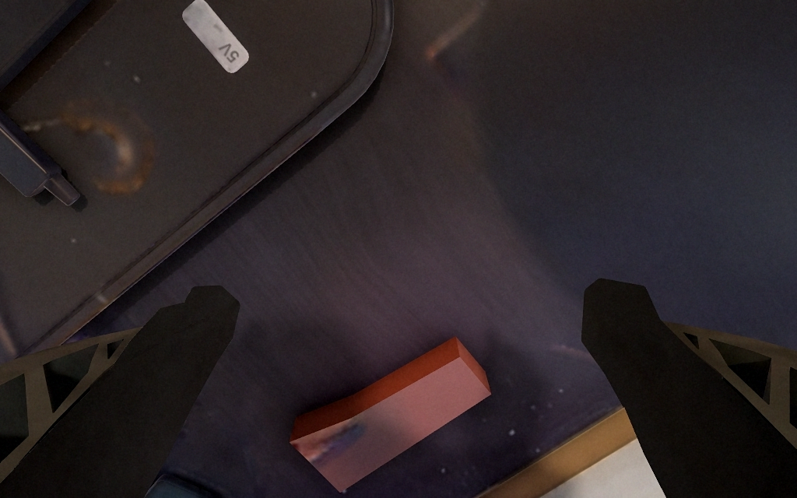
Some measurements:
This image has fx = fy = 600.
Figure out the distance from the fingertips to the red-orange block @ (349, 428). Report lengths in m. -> 0.097 meters
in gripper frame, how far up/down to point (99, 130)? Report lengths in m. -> Up 0.029 meters
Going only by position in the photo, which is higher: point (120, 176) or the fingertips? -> Point (120, 176)
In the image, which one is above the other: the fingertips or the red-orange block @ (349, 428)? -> The fingertips
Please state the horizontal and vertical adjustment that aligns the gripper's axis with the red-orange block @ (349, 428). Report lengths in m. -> Left 0.016 meters, down 0.075 meters
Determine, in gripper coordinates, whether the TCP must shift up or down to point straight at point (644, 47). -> Up
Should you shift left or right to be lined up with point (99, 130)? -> Left
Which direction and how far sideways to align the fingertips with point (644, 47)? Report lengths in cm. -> Right 7.7 centimeters
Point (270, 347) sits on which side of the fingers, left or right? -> Left
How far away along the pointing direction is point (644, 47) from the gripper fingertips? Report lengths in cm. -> 7.5 centimeters
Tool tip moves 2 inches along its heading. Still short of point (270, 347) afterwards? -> Yes
